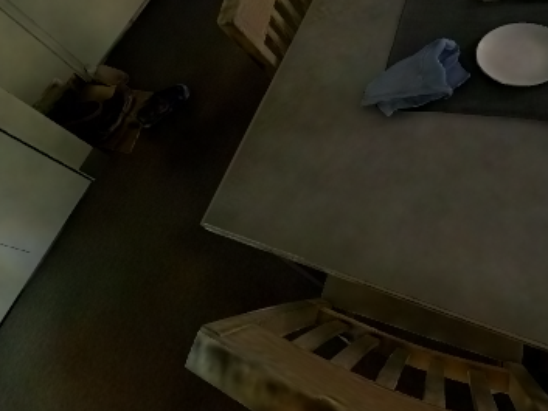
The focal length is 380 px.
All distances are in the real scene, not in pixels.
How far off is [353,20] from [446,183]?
0.421 metres

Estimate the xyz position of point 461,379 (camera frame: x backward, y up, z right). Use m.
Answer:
(-0.662, -0.285, 0.321)

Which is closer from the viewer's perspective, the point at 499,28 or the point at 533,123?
the point at 533,123

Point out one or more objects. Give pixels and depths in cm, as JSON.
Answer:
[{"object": "white plate", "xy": [523, 50], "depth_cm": 57.9}, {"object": "shoe", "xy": [159, 104], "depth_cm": 187.6}, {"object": "blue cloth napkin", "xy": [426, 75], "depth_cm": 59.6}]

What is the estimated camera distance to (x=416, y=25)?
68.0 centimetres

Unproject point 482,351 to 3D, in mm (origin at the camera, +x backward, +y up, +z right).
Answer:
(-735, -270, 400)

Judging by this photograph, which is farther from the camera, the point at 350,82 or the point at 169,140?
the point at 169,140

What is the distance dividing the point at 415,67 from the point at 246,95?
4.259 ft

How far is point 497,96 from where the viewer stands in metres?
0.573

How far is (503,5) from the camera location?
0.626 meters

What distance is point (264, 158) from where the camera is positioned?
70.1cm

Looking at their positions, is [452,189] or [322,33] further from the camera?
[322,33]

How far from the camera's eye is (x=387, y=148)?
618 mm

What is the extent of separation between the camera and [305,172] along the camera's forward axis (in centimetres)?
66.0

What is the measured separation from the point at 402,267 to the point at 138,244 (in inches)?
54.13

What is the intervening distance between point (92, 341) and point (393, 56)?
4.989 ft

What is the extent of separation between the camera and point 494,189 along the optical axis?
533 mm

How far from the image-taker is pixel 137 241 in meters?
1.711
